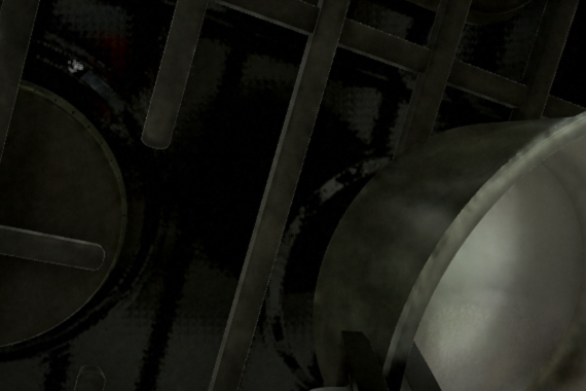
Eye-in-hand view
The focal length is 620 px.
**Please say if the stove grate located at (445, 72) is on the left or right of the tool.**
Right, no doubt.

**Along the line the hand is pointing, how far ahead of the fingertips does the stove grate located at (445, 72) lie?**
Still 96 mm.

